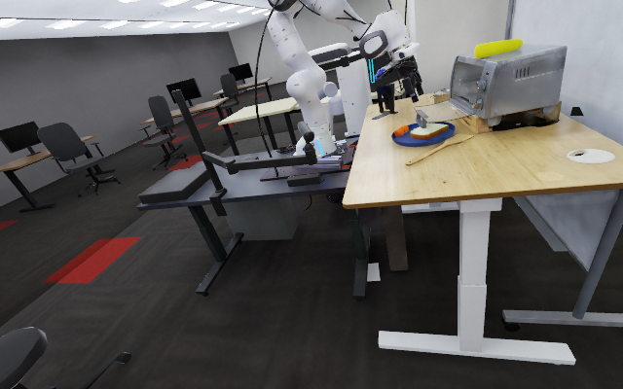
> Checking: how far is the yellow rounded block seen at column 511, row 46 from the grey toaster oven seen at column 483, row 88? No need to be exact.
Straight-line distance, the yellow rounded block seen at column 511, row 46 to the grey toaster oven seen at column 483, row 88: 0.19m.
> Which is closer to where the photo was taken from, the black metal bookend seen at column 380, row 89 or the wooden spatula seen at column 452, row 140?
Comparing the black metal bookend seen at column 380, row 89 and the wooden spatula seen at column 452, row 140, the smaller distance from the camera belongs to the wooden spatula.
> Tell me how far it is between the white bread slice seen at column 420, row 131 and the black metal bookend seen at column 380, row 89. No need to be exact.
Measured in 3D, the distance from the white bread slice seen at column 420, row 131 to the black metal bookend seen at column 380, row 89 is 0.51m.
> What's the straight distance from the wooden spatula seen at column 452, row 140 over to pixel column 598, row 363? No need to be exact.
The wooden spatula seen at column 452, row 140 and pixel column 598, row 363 are 0.99m apart.
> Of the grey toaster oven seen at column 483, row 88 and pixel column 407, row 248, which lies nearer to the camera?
Comparing the grey toaster oven seen at column 483, row 88 with pixel column 407, row 248, the nearer to the camera is the grey toaster oven seen at column 483, row 88.
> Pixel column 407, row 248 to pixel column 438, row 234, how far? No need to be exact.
The distance separating pixel column 407, row 248 and pixel column 438, row 234 is roughly 0.24m.
